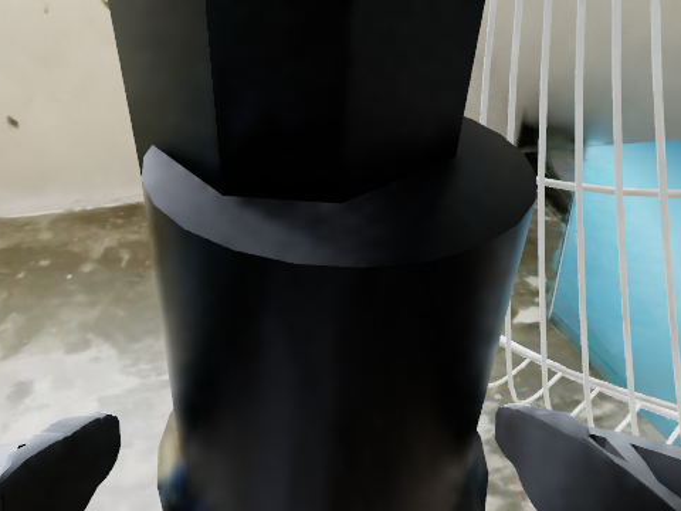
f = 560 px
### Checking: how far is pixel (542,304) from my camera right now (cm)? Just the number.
13.4

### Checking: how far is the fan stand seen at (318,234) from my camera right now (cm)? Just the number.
4.9

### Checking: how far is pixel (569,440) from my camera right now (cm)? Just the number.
9.4

